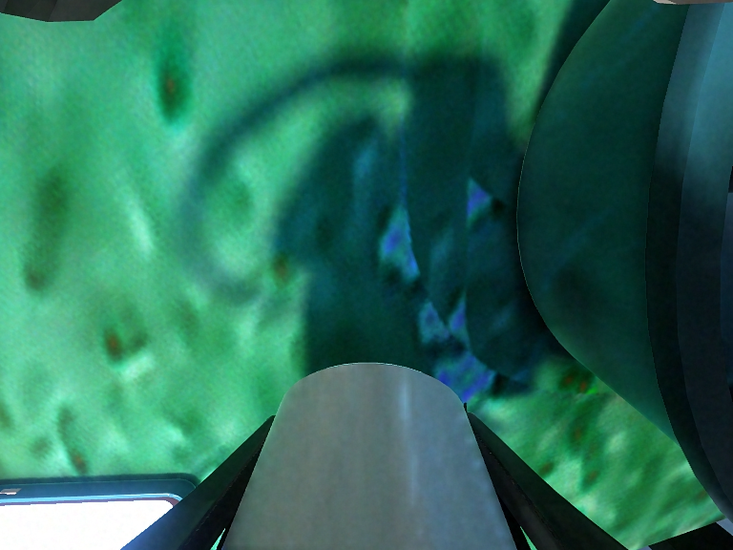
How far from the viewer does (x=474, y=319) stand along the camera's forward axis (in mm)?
119

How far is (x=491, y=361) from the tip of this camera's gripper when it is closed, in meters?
0.08

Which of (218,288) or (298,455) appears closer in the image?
(298,455)

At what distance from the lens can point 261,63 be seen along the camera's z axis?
3.79 inches

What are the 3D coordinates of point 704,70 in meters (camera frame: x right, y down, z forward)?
(0.056, -0.034, 0.036)

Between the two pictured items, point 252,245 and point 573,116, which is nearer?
point 573,116

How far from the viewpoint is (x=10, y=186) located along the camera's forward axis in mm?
101

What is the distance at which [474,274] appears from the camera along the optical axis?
0.12 m

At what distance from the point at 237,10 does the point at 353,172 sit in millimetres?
80

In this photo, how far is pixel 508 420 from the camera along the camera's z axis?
0.13m

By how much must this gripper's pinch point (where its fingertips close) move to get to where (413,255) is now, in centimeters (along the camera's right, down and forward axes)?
(2.2, -7.0, 2.4)

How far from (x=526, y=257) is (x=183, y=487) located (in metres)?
0.22

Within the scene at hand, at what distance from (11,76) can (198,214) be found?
0.09 m

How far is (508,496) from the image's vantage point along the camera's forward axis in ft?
0.19

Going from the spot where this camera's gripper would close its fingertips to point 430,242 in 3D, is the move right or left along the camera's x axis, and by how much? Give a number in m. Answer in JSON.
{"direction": "right", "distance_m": 0.031}

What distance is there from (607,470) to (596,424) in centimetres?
3.5

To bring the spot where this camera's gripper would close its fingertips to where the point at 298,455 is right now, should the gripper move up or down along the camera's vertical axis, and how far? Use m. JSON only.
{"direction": "up", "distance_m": 0.020}

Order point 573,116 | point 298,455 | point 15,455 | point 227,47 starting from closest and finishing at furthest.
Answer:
point 298,455 < point 573,116 < point 227,47 < point 15,455

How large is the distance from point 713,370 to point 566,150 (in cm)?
6.9

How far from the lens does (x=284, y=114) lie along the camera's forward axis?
0.327ft

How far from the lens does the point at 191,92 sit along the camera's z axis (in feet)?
0.32

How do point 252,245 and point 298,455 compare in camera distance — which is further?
point 252,245

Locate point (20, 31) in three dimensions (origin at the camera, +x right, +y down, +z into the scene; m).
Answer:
(-0.144, -0.101, 0.092)

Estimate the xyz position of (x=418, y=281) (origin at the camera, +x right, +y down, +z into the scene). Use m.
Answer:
(0.027, 0.003, 0.114)

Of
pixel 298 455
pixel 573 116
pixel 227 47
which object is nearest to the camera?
pixel 298 455

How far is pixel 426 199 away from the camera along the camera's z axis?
108 millimetres

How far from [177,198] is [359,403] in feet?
0.40
